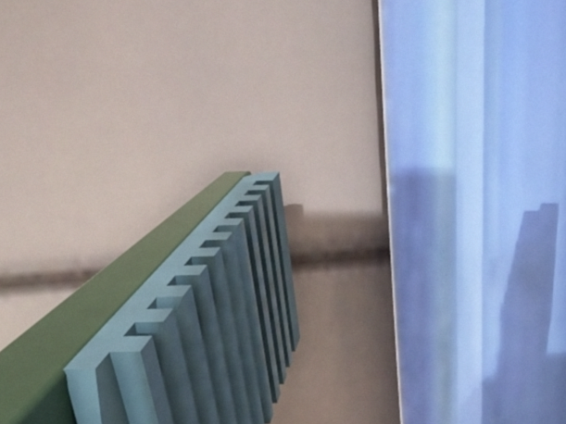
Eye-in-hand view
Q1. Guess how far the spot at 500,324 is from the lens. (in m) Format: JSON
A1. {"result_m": 0.117}

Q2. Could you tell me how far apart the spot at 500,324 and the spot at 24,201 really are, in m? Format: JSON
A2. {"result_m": 0.085}

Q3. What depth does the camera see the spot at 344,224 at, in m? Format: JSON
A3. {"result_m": 0.112}

